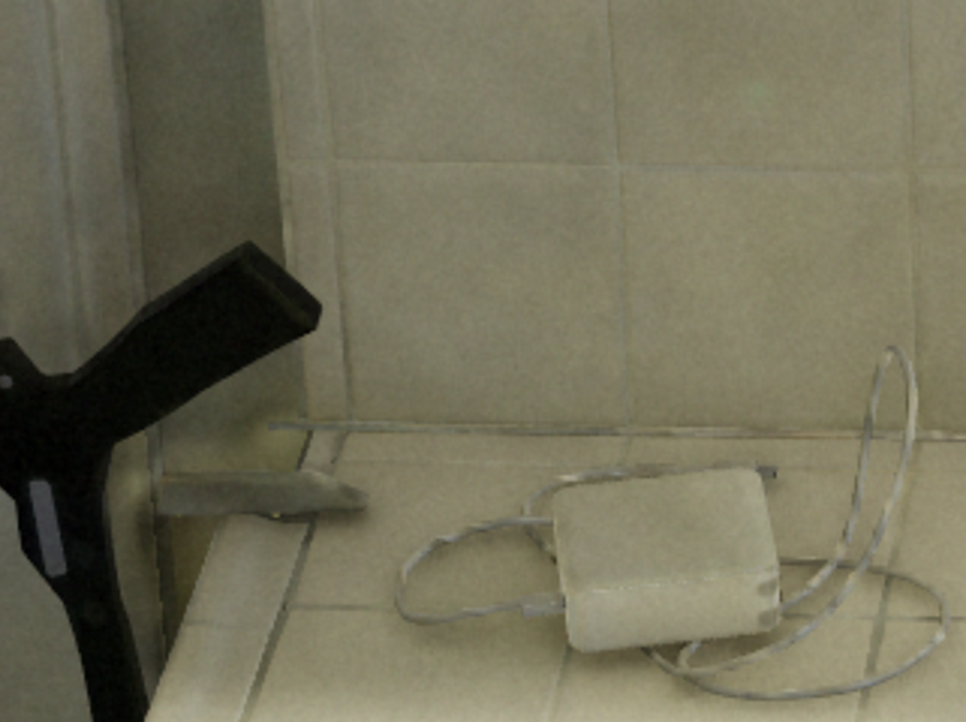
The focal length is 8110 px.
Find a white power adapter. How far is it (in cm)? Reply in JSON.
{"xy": [714, 524], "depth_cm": 295.4}
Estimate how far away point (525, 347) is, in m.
3.08
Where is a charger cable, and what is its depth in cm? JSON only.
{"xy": [943, 621], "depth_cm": 294.1}
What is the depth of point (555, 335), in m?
3.07
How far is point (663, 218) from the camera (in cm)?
303.7
